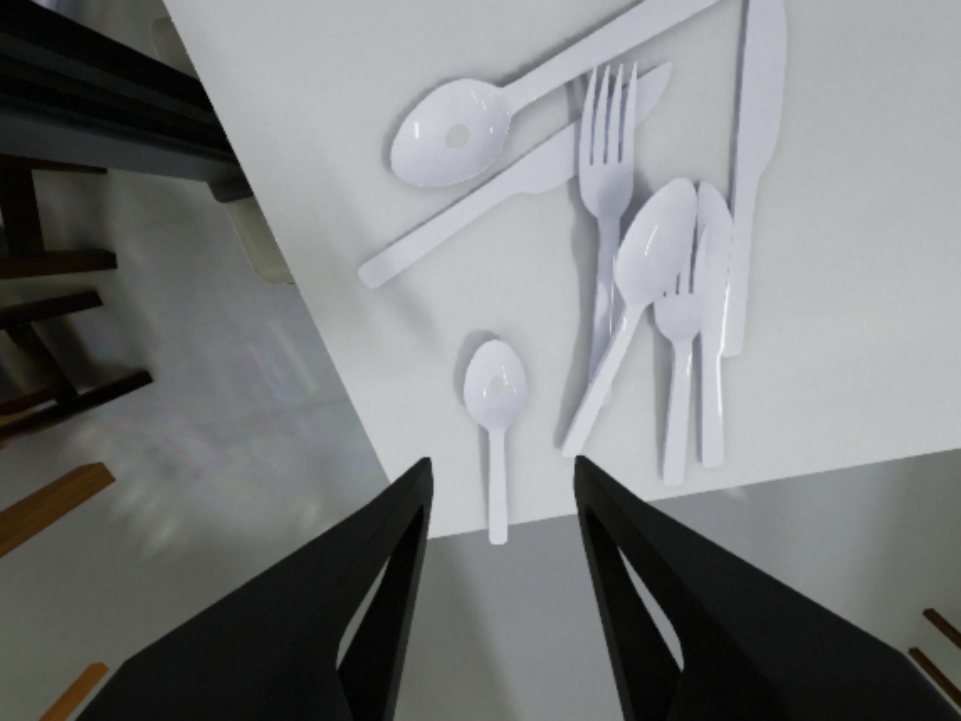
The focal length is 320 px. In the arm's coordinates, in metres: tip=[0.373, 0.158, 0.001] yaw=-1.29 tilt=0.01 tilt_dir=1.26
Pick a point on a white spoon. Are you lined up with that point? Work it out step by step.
White spoon: pixel (483, 362)
Where the gripper would land: (502, 378)
Offset right in the image ≈ -0.010 m
Offset up in the image ≈ 0.011 m
Image right, in the arm's axes = (cos(yaw), sin(yaw)) = (cos(-1.29), sin(-1.29)) = (0.277, -0.961)
Image up, in the arm's axes = (-sin(yaw), cos(yaw)) = (0.961, 0.277)
Move = offset right × image right + offset up × image up = -0.010 × (0.277, -0.961) + 0.011 × (0.961, 0.277) = (0.008, 0.013) m
Target = tip + move = (0.373, 0.158) + (0.008, 0.013) = (0.381, 0.171) m
Distance to move = √(0.008² + 0.013²) = 0.015 m
Lined up (within 0.02 m)? 0.015 < 0.02, so yes
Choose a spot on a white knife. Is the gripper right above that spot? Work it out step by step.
White knife: pixel (711, 441)
Where the gripper would land: (502, 378)
Offset right in the image ≈ 0.122 m
Offset up in the image ≈ -0.040 m
Image right, in the arm's axes = (cos(yaw), sin(yaw)) = (cos(-1.29), sin(-1.29)) = (0.277, -0.961)
Image up, in the arm's axes = (-sin(yaw), cos(yaw)) = (0.961, 0.277)
Move = offset right × image right + offset up × image up = 0.122 × (0.277, -0.961) + (-0.040) × (0.961, 0.277) = (-0.005, -0.128) m
Target = tip + move = (0.373, 0.158) + (-0.005, -0.128) = (0.368, 0.030) m
Distance to move = √((-0.005)² + (-0.128)²) = 0.128 m
Lined up (within 0.02 m)? 0.128 ≥ 0.02, so no
